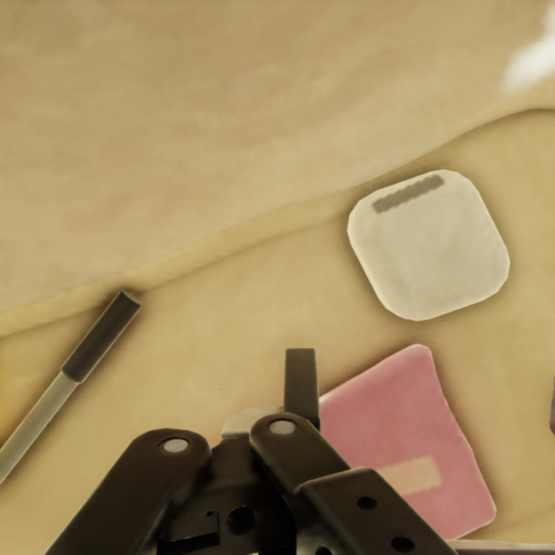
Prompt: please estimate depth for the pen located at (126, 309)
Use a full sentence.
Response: From the viewpoint of this photo, the pen located at (126, 309) is 19.8 cm away.

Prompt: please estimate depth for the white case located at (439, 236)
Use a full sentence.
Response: From the viewpoint of this photo, the white case located at (439, 236) is 18.5 cm away.

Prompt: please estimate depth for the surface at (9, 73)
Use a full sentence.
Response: From the viewpoint of this photo, the surface at (9, 73) is 10.5 cm away.

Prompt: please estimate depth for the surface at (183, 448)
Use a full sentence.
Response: From the viewpoint of this photo, the surface at (183, 448) is 11.2 cm away.

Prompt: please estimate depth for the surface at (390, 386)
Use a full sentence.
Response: From the viewpoint of this photo, the surface at (390, 386) is 19.7 cm away.

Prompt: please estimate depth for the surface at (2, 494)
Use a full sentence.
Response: From the viewpoint of this photo, the surface at (2, 494) is 20.8 cm away.

